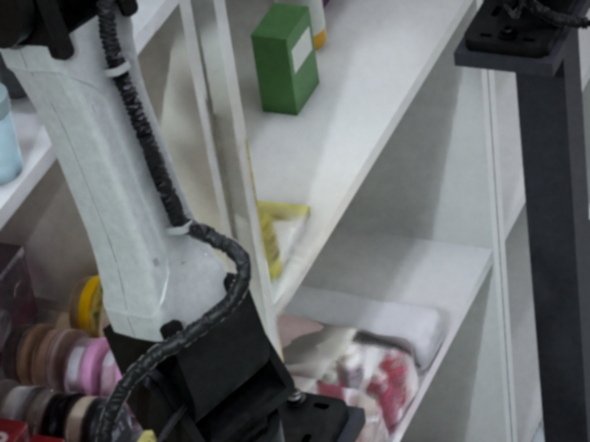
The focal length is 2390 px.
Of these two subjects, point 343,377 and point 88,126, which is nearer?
point 88,126

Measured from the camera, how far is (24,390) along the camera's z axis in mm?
2071

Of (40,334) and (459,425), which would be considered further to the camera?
(459,425)

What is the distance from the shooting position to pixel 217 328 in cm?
138.9

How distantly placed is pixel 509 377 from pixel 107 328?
1.577m

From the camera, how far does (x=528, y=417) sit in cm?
306.5

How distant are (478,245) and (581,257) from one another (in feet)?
2.491

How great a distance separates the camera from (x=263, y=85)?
8.111ft

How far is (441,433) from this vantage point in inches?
117.65

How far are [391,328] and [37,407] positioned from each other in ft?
2.181

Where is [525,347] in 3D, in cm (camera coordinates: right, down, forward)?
(30.6, 16.8, 317.7)

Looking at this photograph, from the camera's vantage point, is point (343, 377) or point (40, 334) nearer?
point (40, 334)

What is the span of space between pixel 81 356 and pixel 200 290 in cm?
73.7

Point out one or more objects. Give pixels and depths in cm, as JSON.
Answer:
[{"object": "carton", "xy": [290, 67], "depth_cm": 244.4}]

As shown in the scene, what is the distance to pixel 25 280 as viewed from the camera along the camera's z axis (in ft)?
7.311

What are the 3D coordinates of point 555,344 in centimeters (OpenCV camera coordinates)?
(23.1, 11.0, 212.2)

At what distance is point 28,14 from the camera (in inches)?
49.99

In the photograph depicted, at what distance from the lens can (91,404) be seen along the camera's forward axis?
204.6 cm
